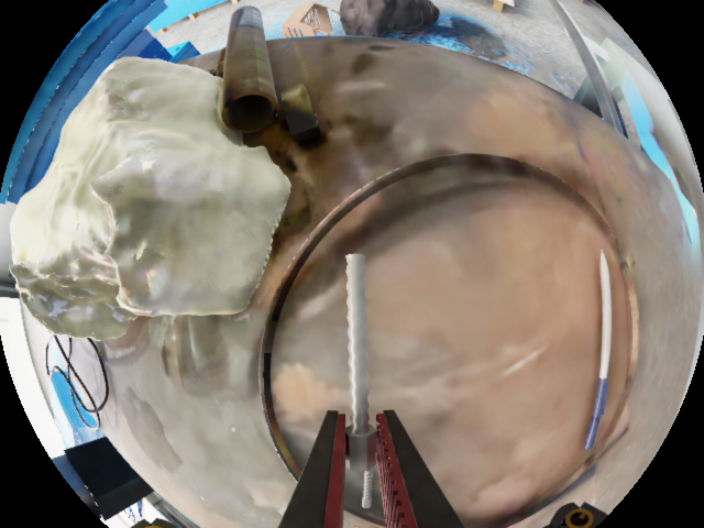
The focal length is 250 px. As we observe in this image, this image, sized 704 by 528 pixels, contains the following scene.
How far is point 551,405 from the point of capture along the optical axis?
0.109m

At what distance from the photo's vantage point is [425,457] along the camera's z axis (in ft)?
0.388

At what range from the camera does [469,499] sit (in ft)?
0.345

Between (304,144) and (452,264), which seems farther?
(304,144)

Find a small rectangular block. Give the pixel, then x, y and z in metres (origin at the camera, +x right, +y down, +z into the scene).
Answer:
[300, 99], at (-0.042, -0.135, 0.169)

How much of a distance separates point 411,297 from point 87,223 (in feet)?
0.686

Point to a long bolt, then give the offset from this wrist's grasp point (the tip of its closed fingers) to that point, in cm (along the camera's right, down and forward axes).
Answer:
(363,437), offset (0.1, -0.5, -0.6)

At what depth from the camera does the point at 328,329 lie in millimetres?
141

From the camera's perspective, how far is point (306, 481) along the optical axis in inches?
1.71

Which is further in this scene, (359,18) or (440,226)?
(359,18)

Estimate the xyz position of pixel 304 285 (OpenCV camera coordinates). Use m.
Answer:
(-0.029, 0.013, 0.147)

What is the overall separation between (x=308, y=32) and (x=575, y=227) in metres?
1.528

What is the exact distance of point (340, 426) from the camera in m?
0.077

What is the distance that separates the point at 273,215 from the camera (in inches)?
6.36

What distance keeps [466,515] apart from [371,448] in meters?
0.143

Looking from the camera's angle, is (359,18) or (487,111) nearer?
(487,111)

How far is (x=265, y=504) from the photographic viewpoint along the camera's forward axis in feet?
0.431

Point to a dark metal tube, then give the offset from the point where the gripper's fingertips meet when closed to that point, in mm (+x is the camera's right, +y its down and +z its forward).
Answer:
[245,55], offset (-98, -256, 65)

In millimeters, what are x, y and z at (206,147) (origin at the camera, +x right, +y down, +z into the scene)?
(-98, -78, 133)

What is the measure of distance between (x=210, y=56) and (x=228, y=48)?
14.4 cm
